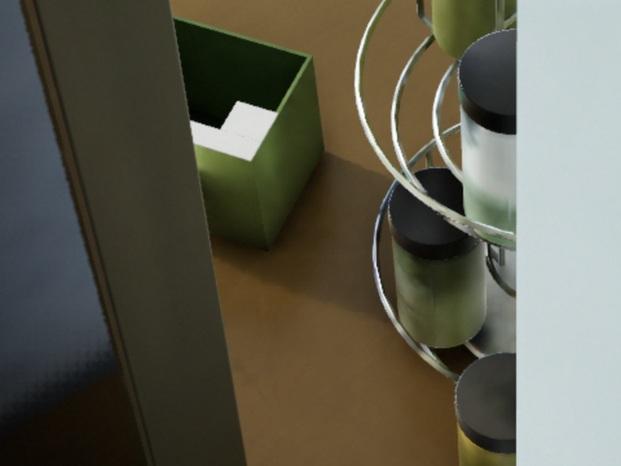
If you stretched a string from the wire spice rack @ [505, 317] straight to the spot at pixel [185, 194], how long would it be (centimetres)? 30.5 cm.
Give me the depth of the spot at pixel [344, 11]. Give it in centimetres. 107.3 cm.
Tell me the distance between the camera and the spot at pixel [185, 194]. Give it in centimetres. 67.2 cm.
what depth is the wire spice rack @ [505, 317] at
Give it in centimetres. 93.9 cm.
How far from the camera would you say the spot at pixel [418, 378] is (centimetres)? 93.0 cm.
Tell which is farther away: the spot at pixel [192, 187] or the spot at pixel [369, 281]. The spot at pixel [369, 281].
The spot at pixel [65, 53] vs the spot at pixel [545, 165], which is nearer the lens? The spot at pixel [545, 165].
